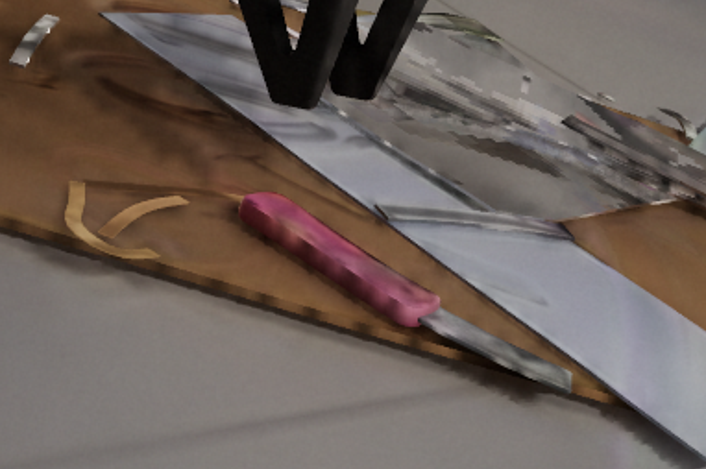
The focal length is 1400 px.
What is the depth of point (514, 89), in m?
0.58
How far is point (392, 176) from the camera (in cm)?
48.7
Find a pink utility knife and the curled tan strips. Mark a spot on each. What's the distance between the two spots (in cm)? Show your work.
Pink utility knife: pixel (267, 220), depth: about 41.3 cm
Curled tan strips: pixel (78, 196), depth: about 40.0 cm
Gap in the image plane: about 5.4 cm
Depth gap = 41.3 - 40.0 = 1.3 cm
Total distance = sqrt(gap in the image plane^2 + depth gap^2) = sqrt(5.4^2 + 1.3^2) = 5.6 cm
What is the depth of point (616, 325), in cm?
43.3
